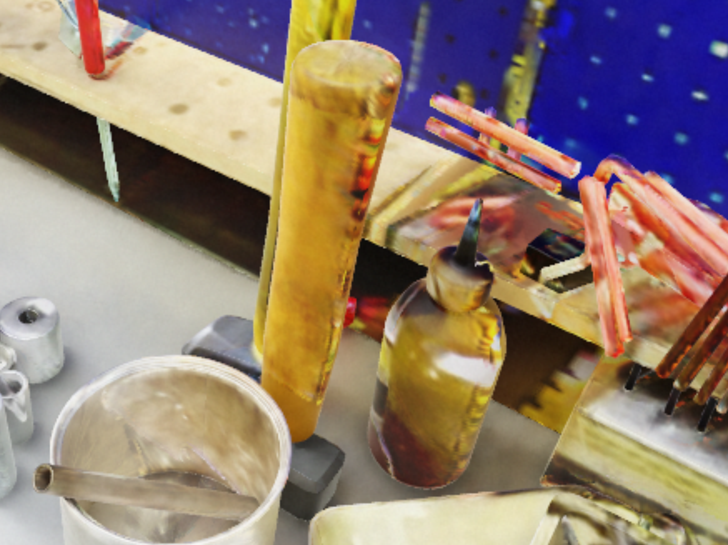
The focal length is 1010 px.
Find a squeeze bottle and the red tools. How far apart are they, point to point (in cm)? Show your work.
Squeeze bottle: at (445, 415), depth ≈ 48.7 cm
Red tools: at (673, 240), depth ≈ 43.8 cm
Gap in the image plane ≈ 12.3 cm
Depth gap = 48.7 − 43.8 = 4.9 cm
Total distance = √(gap in the image plane² + depth gap²) = √(12.3² + 4.9²) = 13.2 cm
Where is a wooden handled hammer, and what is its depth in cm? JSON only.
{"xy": [329, 145], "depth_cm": 37.9}
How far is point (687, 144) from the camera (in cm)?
50.1
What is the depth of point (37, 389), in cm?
57.4
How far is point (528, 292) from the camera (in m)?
0.501
